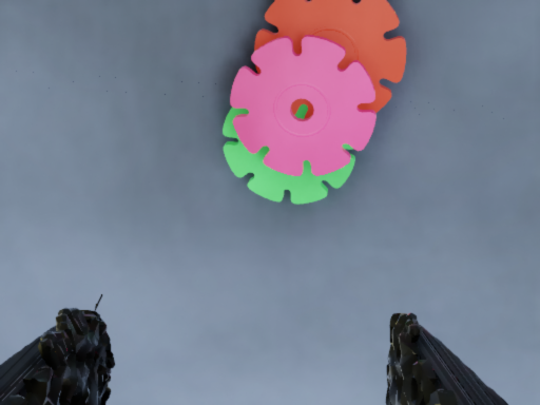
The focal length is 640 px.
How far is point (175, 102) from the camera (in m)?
0.16
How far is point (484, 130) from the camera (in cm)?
14.8
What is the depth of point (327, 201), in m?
0.17
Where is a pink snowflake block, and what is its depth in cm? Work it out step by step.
Location: (292, 71)
Opposite edges: (251, 57), (344, 143)
Size in the image = sqrt((344 - 251)^2 + (143 - 57)^2) = 127 px
Actual size ≈ 2.9 cm
Depth = focal length * actual size / size in the image = 640 * 2.9 / 127 = 14.6 cm
